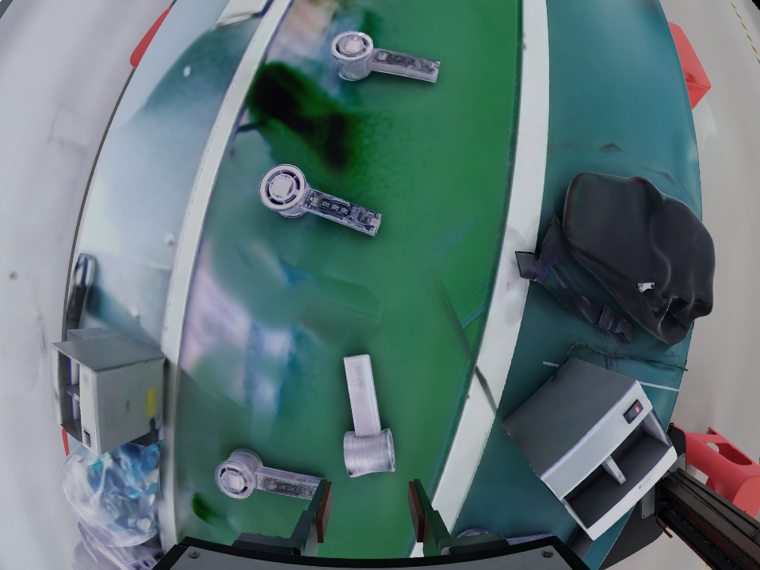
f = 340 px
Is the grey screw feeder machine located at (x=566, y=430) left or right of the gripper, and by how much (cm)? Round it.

right by 18 cm

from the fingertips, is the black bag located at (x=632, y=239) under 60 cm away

yes

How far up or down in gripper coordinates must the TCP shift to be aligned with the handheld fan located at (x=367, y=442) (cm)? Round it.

down by 3 cm

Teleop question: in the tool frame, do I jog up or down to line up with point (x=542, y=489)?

down

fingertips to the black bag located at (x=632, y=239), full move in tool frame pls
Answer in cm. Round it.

right by 30 cm, up by 20 cm, forward by 10 cm

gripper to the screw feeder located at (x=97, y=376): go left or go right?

left

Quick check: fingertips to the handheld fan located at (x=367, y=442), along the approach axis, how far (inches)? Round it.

7 in

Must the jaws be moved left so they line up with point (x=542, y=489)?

no

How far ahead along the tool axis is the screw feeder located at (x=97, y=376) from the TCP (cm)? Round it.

12 cm

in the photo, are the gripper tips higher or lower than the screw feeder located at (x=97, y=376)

lower

